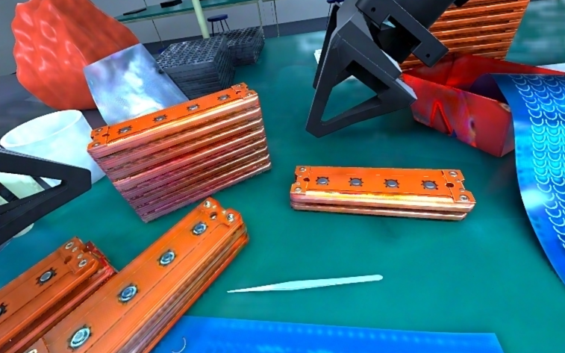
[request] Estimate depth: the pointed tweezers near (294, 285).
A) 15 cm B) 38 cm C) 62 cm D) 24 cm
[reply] D
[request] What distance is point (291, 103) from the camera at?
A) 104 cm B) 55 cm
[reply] B
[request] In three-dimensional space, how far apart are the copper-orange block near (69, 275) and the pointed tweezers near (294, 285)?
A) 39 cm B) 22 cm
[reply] B
